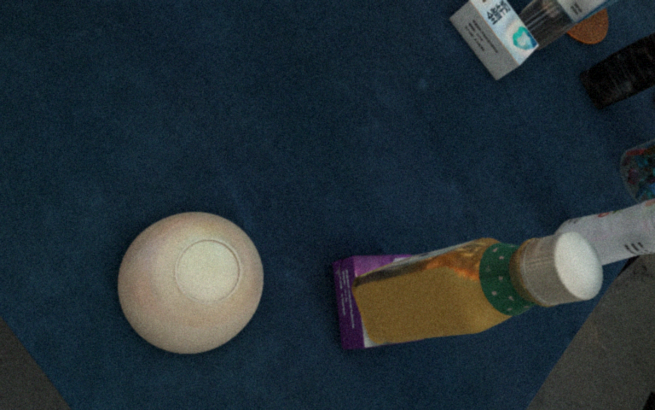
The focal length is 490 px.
greater camera distance (the white milk carton at [508, 50], the bowl at [198, 284]): white milk carton
farthest of the spot at [619, 168] and the amber tea bottle at [434, 301]: spot at [619, 168]
sensor-to-dark bottle at [603, 79] distance (m): 0.722
range the white milk carton at [508, 50] to the spot at [8, 345] (m): 1.004
est. distance the dark bottle at [603, 79] to the bowl at [198, 284] (m): 0.664
depth order the spot at [95, 248] vs the spot at [193, 105] - farther: spot at [193, 105]
